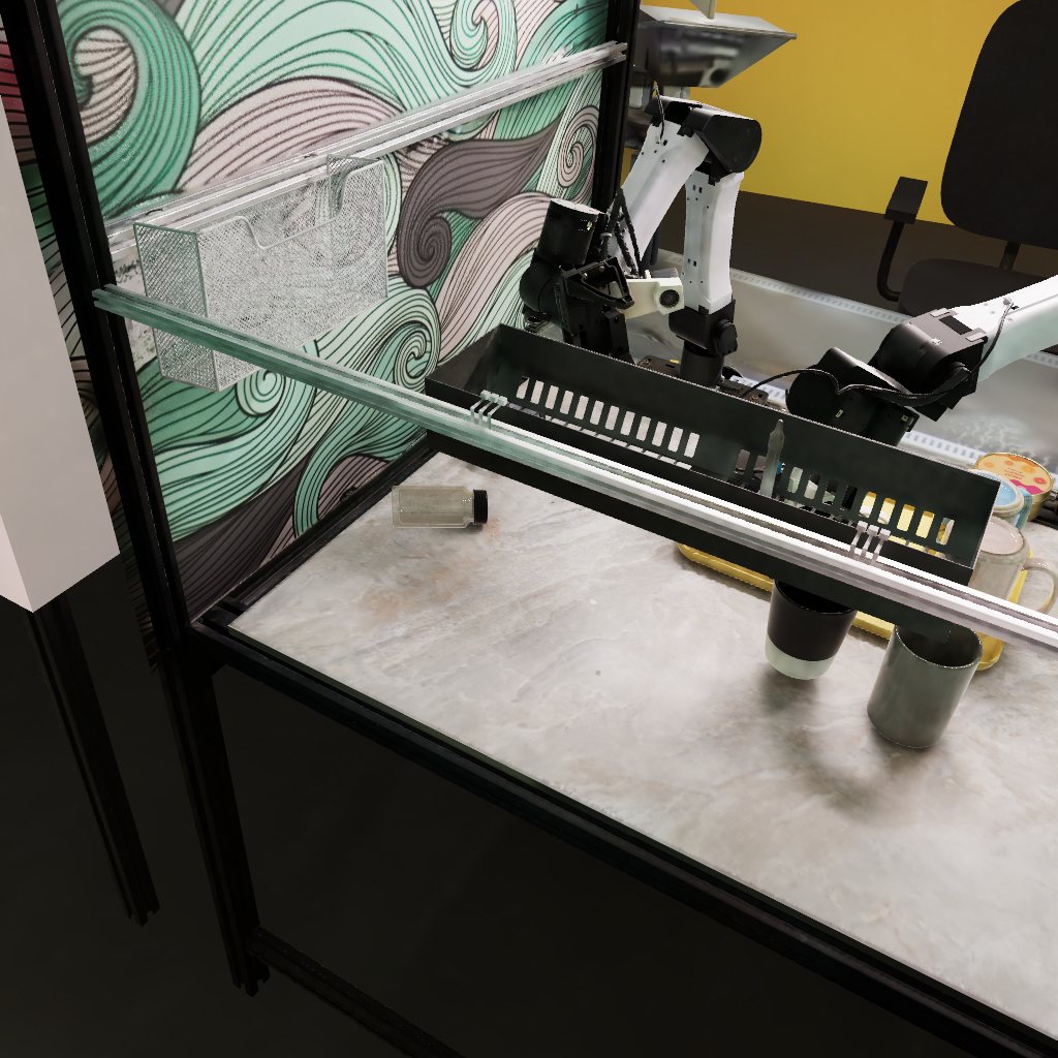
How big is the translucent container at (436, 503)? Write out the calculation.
Actual size: about 9.8 cm
Edges: (391, 506), (474, 506)
Size in pixels = 474 - 391 = 83 px
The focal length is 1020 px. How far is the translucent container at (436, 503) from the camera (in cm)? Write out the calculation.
Distance from the camera = focal length * actual size / size in pixels = 1020 * 9.8 / 83 = 120.4 cm
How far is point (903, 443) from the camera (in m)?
1.438
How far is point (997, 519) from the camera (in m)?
1.107
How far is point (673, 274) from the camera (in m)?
1.125
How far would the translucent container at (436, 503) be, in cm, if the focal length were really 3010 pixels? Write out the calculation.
Distance from the camera = focal length * actual size / size in pixels = 3010 * 9.8 / 83 = 355.4 cm
